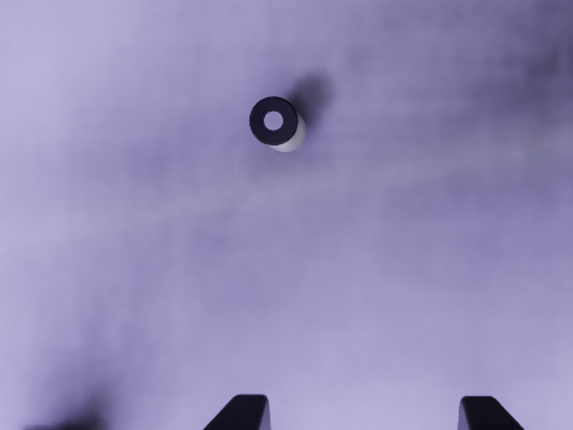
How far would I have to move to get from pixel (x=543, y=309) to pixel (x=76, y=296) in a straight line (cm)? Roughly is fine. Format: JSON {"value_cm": 9}
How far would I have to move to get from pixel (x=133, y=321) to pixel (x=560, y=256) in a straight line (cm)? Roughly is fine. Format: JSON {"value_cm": 8}
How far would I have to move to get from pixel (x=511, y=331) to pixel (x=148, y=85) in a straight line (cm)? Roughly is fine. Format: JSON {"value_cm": 8}
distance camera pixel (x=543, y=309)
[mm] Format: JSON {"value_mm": 131}
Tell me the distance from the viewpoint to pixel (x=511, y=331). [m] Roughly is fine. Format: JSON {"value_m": 0.13}
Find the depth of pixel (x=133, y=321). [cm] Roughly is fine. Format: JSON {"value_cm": 14}
